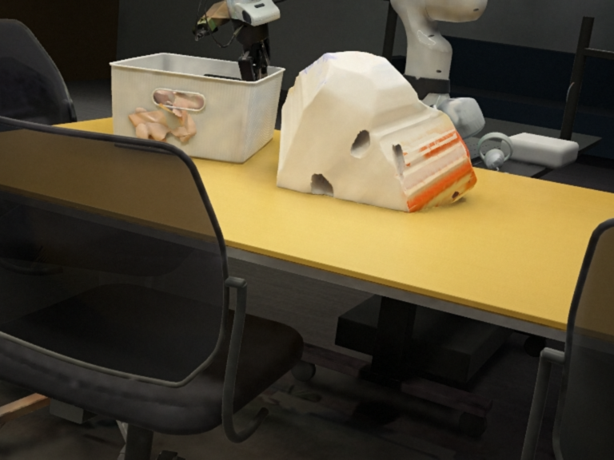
[INFO] the white bag at pixel <355, 150> depth from viewpoint: 151 cm
[INFO] the white plastic bin at pixel <245, 116> observed depth: 168 cm
[INFO] front-most of pixel <124, 93>, pixel <374, 365>: pixel <124, 93>
